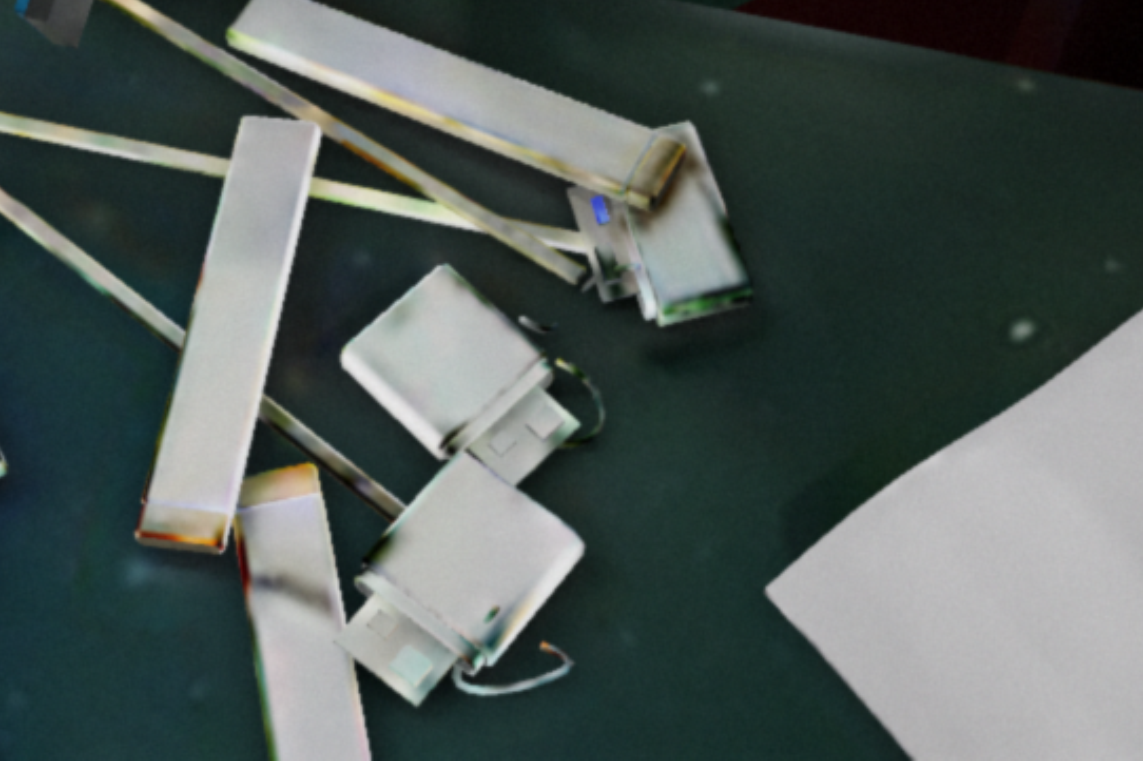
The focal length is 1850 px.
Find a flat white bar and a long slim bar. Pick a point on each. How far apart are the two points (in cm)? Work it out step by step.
Flat white bar: pixel (315, 703), depth ≈ 45.3 cm
Long slim bar: pixel (192, 456), depth ≈ 48.0 cm
Offset across the image ≈ 6.6 cm
Depth offset = 48.0 - 45.3 = 2.7 cm
Straight-line distance = sqrt(offset across the image^2 + depth offset^2) = sqrt(6.6^2 + 2.7^2) = 7.1 cm
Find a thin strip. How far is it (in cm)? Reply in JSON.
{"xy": [414, 176], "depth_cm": 53.8}
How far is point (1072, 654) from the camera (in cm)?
46.0
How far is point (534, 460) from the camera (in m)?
0.488
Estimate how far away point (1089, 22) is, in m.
0.704
